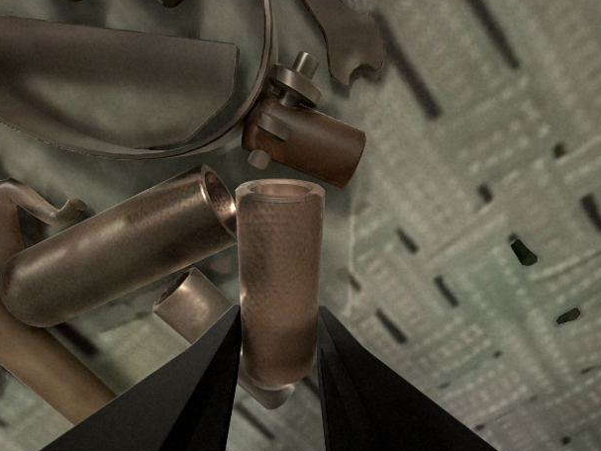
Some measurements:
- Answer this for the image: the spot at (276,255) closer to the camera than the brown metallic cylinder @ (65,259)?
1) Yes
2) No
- 1) Yes
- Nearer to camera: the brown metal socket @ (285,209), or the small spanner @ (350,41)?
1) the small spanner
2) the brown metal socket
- 2) the brown metal socket
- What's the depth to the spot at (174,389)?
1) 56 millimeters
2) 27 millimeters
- 1) 56 millimeters
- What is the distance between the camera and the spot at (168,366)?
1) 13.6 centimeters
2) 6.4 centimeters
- 2) 6.4 centimeters
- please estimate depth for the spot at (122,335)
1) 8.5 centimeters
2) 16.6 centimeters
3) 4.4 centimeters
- 2) 16.6 centimeters
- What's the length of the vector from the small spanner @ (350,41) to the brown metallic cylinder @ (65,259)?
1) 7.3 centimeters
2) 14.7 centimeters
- 2) 14.7 centimeters
